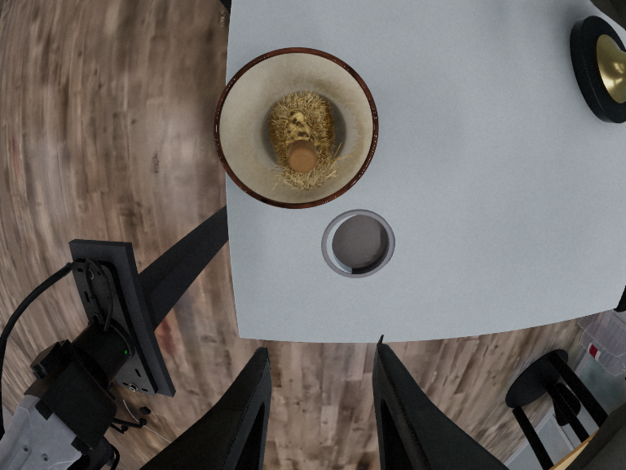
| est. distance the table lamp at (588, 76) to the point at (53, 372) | 591 mm |
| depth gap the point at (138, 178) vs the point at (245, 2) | 816 mm |
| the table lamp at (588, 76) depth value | 155 mm |
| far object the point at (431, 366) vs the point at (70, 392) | the point at (431, 366) |
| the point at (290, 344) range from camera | 1230 mm |
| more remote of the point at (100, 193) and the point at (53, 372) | the point at (100, 193) |
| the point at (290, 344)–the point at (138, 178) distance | 988 mm |
